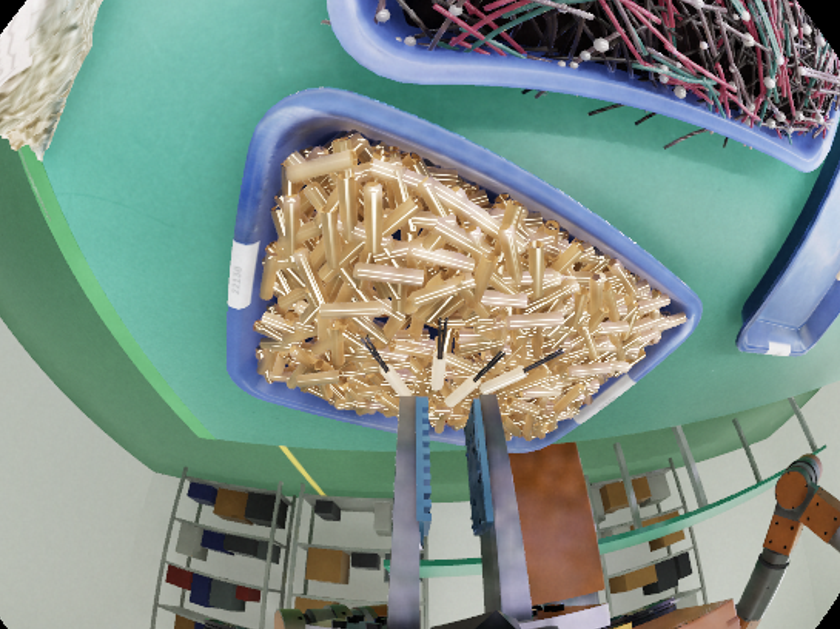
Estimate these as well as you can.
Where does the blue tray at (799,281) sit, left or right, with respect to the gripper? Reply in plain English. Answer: From what I can see, right.
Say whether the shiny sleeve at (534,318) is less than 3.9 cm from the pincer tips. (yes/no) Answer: no
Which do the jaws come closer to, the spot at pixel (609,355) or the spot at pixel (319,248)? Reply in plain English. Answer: The spot at pixel (319,248) is closer.
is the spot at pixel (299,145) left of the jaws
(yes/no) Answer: yes
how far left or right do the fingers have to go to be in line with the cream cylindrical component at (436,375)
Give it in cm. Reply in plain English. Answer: From here, 0.1 cm to the left.
